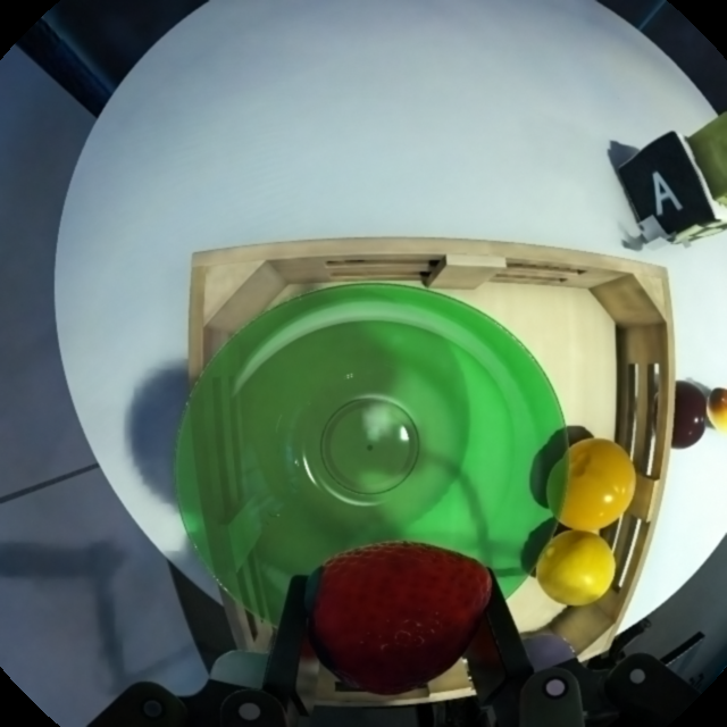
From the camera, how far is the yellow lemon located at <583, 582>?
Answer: about 5.4 inches
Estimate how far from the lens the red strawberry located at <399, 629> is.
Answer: about 2.0 inches
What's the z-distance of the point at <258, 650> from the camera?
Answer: about 5.9 inches
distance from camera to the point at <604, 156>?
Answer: about 7.6 inches
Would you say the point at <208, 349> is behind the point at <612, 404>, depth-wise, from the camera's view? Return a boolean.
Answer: false
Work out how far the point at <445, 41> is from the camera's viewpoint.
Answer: about 7.7 inches
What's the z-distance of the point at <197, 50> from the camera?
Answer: about 7.7 inches
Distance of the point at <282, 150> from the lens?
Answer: about 7.7 inches
